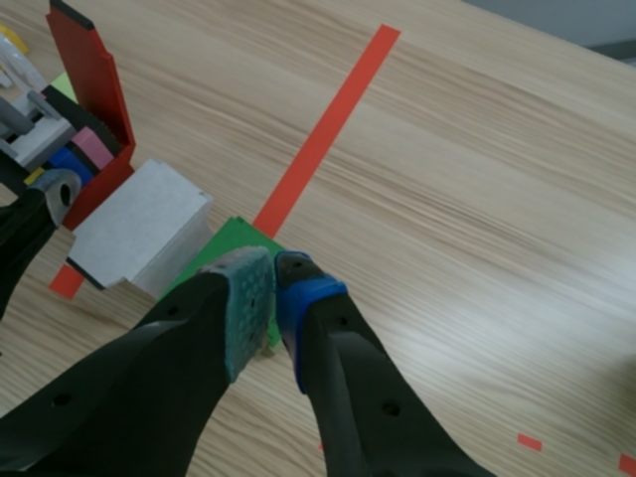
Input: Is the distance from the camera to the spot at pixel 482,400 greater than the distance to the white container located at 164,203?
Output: yes
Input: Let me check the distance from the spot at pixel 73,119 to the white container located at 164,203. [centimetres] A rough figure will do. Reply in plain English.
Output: Straight-line distance, the spot at pixel 73,119 to the white container located at 164,203: 7 centimetres.
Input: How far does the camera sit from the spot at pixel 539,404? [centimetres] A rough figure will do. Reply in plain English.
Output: Seen from the camera, the spot at pixel 539,404 lies at a depth of 28 centimetres.
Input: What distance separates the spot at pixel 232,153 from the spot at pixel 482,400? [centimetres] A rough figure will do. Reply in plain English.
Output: The vector from the spot at pixel 232,153 to the spot at pixel 482,400 has a length of 26 centimetres.
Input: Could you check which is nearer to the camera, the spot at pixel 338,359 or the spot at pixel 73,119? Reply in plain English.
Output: In the comparison between the spot at pixel 338,359 and the spot at pixel 73,119, the closer to the camera is the spot at pixel 338,359.
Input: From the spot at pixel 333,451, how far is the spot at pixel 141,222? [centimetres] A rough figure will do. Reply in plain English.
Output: The distance separating the spot at pixel 333,451 and the spot at pixel 141,222 is roughly 20 centimetres.
